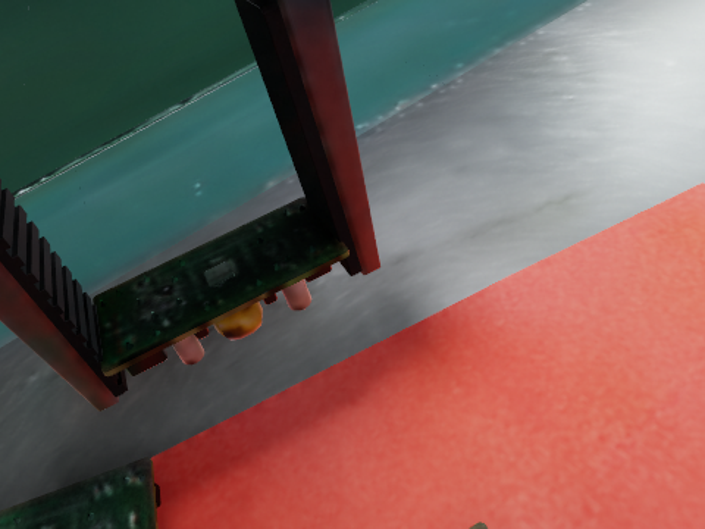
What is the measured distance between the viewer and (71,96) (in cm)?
31.5

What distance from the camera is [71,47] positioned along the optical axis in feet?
1.159

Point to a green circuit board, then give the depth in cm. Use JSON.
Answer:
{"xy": [135, 324], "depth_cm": 12.4}

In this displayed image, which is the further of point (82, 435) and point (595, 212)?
point (595, 212)

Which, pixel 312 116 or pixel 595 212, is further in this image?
pixel 595 212

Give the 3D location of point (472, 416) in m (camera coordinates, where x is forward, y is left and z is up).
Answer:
(0.151, -0.031, -0.039)

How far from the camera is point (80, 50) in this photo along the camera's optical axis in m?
0.348

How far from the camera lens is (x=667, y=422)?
14.2 cm

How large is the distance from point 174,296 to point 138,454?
0.206 ft

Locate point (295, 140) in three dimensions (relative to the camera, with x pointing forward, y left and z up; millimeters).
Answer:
(120, 12, 26)

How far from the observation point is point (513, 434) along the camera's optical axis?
14.6cm

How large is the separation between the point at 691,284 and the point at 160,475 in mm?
155

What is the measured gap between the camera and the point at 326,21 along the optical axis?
10.0cm

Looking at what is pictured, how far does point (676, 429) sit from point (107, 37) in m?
0.360

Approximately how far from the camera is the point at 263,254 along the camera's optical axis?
13.2 centimetres

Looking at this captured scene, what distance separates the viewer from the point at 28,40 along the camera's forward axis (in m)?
0.372

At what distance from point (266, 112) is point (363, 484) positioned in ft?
0.578

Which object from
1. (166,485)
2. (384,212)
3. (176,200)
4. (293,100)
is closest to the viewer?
(293,100)
